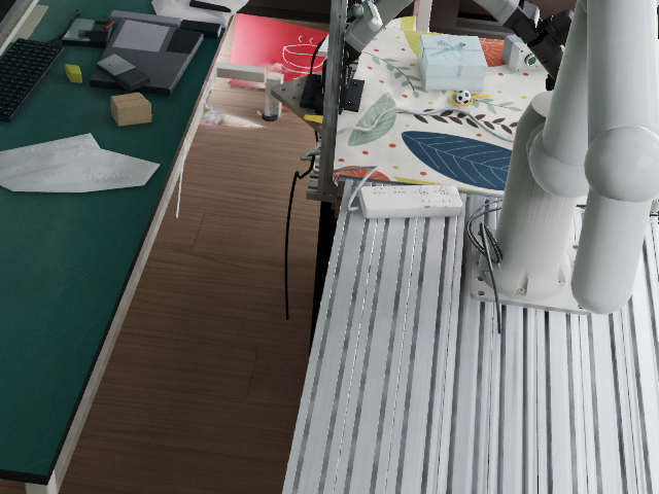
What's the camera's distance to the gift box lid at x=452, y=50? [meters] 3.03 metres.
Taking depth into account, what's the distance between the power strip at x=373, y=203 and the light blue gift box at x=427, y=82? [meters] 0.65 metres.
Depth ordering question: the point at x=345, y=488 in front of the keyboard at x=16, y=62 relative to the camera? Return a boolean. True
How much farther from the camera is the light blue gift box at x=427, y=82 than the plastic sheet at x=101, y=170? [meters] 0.40 metres.
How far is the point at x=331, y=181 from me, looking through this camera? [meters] 2.62 metres.
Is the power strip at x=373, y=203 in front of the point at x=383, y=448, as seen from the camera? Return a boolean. False
